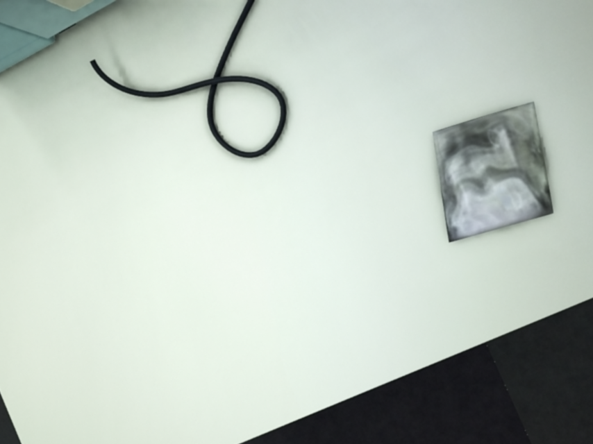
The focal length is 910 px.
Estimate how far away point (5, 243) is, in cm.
124.1
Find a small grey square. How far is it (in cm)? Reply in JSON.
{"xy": [476, 172], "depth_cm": 101.2}
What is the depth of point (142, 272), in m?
1.174
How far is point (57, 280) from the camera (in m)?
1.217
